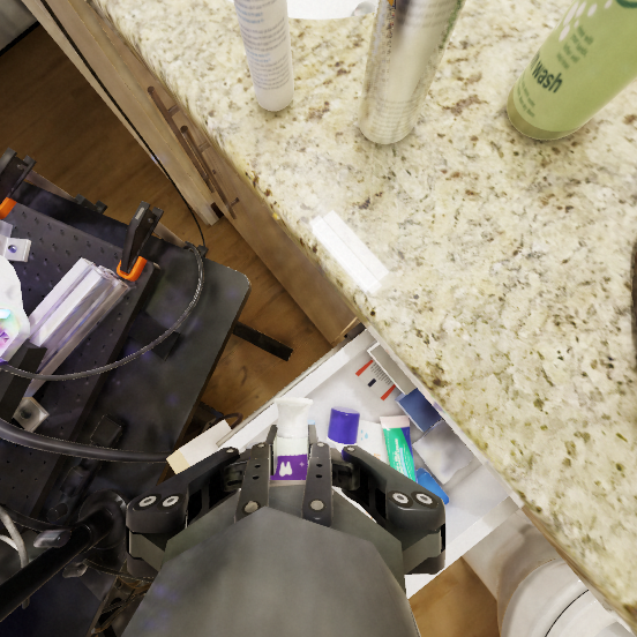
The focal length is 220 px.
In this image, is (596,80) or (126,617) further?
(126,617)

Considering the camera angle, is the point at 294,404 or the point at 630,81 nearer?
the point at 294,404

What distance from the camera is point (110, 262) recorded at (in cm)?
30.5

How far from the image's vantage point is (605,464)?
17.0 cm

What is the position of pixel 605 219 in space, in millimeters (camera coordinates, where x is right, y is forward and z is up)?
(231, 211, 75)

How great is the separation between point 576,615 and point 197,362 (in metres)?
0.996

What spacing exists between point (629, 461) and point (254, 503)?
27.4 cm

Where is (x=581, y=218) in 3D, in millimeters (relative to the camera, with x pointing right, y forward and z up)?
(213, 211, 77)

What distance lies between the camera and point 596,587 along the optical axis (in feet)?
0.525

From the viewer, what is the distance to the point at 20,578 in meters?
0.150

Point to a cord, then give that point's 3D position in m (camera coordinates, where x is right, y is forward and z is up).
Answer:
(200, 264), at (-0.169, 0.296, 0.068)

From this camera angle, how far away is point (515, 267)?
201 millimetres

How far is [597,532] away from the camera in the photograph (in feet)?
0.525

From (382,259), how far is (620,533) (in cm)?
26.6

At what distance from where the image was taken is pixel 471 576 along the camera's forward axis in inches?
32.44

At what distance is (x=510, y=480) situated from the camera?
17.0 cm

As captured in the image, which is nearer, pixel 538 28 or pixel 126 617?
pixel 538 28

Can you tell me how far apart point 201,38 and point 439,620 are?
5.640ft

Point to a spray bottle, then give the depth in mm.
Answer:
(429, 9), 147 mm
